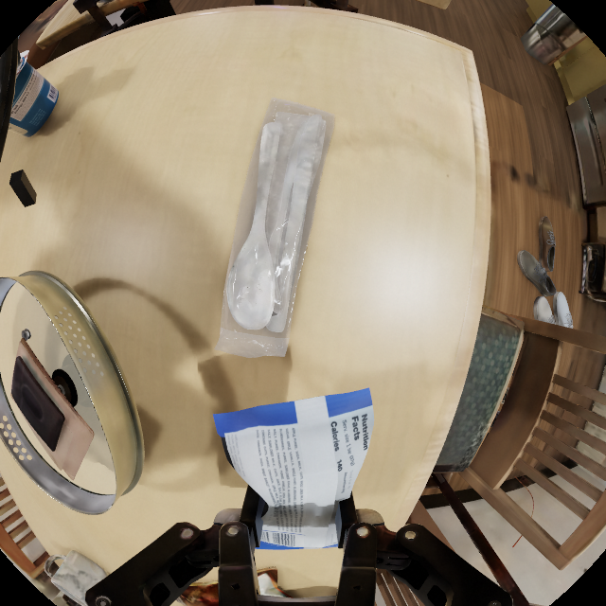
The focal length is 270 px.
Question: The chair at (x=503, y=448) and the plastic cutlery at (x=308, y=135): which one is nearer to the camera?
Answer: the plastic cutlery

Question: For the grey shoe at (x=541, y=284) and the spot at pixel (x=67, y=274), whose distance to the camera is larger?
Answer: the grey shoe at (x=541, y=284)

Question: Of the spot at pixel (x=272, y=560) and the pink rectangular slab at (x=53, y=432), which is a longer way from the camera?
Answer: the spot at pixel (x=272, y=560)

